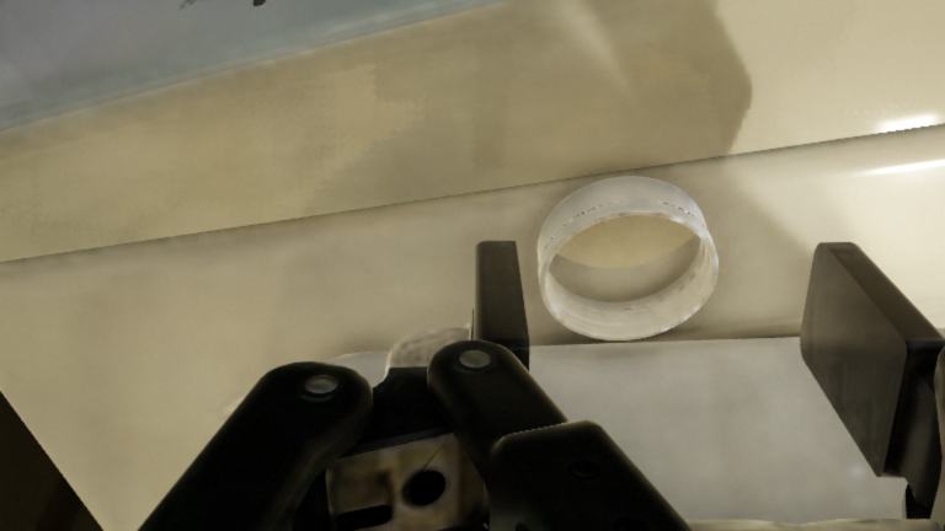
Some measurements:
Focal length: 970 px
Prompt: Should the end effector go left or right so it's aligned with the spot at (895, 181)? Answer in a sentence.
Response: With respect to the fingers, the spot at (895, 181) is located on the right.

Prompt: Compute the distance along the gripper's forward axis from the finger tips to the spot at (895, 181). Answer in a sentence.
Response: The gripper's remaining advance to be level with the spot at (895, 181) is 19mm.

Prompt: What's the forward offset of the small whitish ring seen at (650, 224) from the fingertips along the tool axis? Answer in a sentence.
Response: Looking down the gripper's axis, the fingertips are behind the small whitish ring seen at (650, 224) by 21mm.

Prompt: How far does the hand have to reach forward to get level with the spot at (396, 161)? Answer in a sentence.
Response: Depth-wise, along the approach, the spot at (396, 161) lies in front of the fingers by 18mm.

